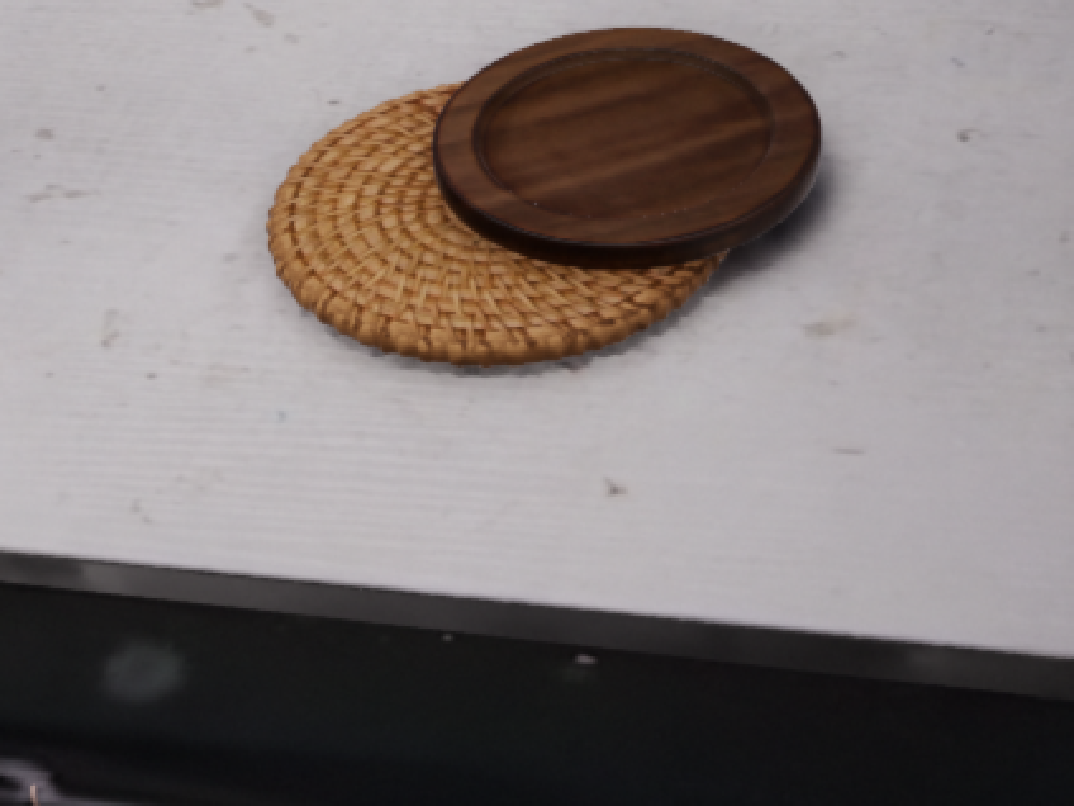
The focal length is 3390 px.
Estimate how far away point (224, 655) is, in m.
0.682
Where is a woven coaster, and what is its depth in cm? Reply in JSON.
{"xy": [376, 234], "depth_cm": 78.4}
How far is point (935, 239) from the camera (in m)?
0.773
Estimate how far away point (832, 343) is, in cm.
74.7
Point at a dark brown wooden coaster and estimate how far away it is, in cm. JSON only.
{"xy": [637, 125], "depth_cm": 79.9}
